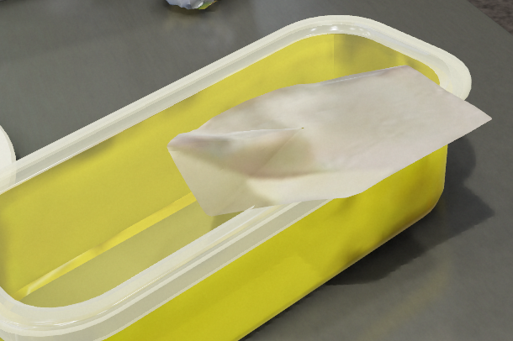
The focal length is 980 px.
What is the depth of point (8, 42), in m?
0.66
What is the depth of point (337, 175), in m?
0.39
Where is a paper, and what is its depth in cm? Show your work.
Position in the image: (394, 133)
Edges: (176, 166), (483, 111)
Size in pixels = sqrt((483 - 176)**2 + (166 - 111)**2) = 312 px
Real size ~ 12.9 cm
Distance = focal length * real size / size in pixels = 980 * 12.9 / 312 = 40.5 cm
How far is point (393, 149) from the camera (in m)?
0.39
